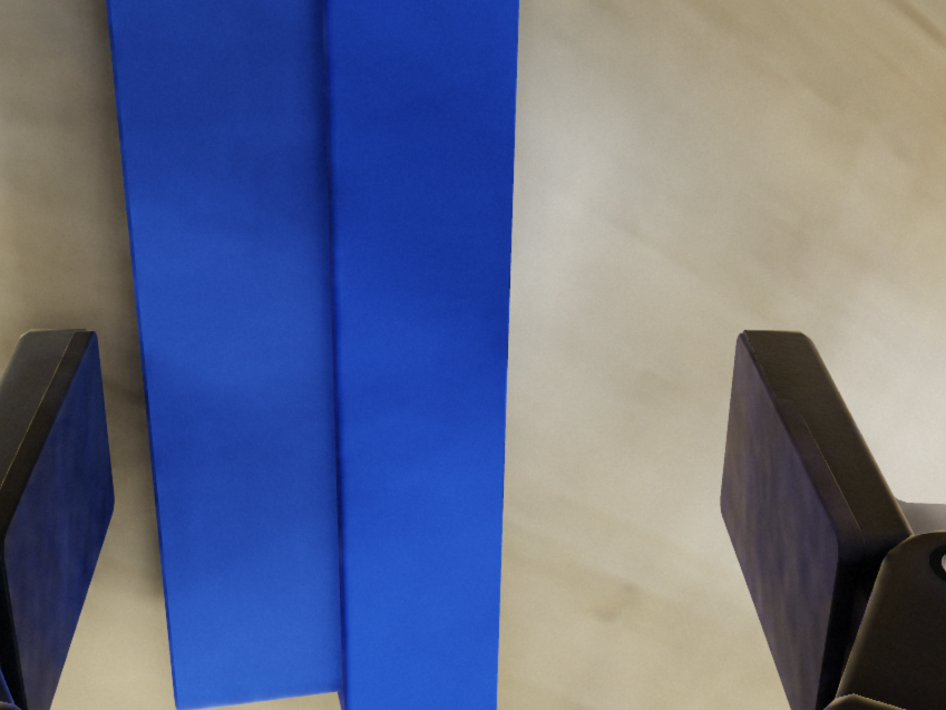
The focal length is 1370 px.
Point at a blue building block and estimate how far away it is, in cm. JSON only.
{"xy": [279, 303], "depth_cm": 14.5}
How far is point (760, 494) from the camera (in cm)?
13.0
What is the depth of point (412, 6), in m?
0.132
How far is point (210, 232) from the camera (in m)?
0.140
